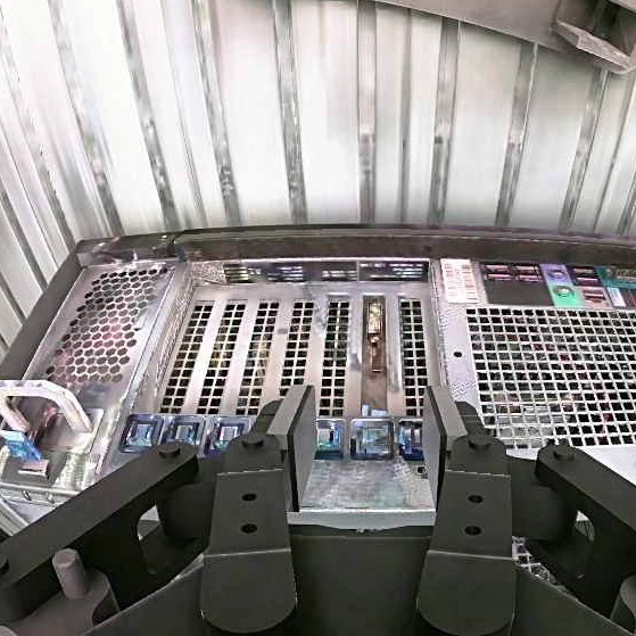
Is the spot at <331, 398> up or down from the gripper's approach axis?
down
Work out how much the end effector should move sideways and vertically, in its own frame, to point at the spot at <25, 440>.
5.6in to the left, 0.8in down
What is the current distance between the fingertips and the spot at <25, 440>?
5.8in
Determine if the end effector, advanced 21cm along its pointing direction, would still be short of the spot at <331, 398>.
no
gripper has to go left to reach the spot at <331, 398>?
yes
